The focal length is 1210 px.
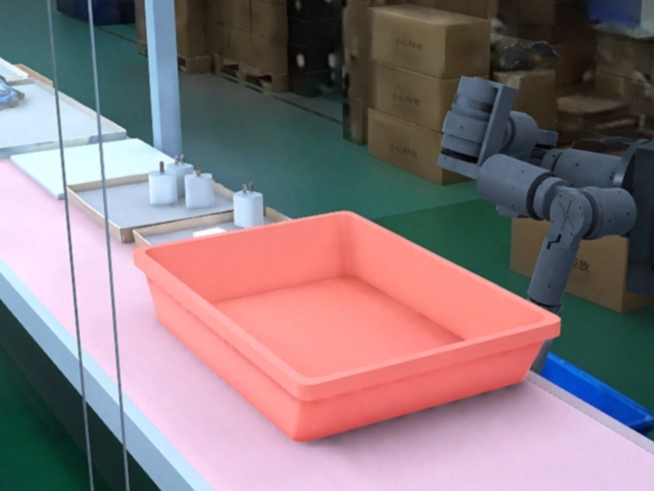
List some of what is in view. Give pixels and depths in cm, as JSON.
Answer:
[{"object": "power adapter", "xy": [253, 208], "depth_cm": 170.7}, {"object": "coral red bin", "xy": [279, 323], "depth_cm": 140.4}]

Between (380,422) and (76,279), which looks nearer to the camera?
(380,422)

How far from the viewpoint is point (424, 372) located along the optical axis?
1153mm

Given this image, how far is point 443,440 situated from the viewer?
3.738 feet

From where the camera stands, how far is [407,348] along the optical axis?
133.1 cm

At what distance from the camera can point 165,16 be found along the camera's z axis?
2.09 meters

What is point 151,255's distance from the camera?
1.44m

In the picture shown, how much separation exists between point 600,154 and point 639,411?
2.579 feet

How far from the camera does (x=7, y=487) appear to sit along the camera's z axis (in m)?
2.01

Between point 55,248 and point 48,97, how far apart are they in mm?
994

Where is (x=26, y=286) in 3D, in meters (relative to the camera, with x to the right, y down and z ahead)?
(-0.384, 0.052, 1.544)

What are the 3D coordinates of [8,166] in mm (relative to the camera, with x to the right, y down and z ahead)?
(-554, -137, 2106)

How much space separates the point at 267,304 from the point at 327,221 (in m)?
0.15

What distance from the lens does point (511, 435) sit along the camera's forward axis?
3.759ft

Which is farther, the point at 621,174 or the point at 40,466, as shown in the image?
the point at 40,466

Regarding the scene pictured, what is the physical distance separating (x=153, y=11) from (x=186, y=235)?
552mm

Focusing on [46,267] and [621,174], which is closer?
[46,267]

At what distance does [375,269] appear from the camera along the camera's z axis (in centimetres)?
150.8
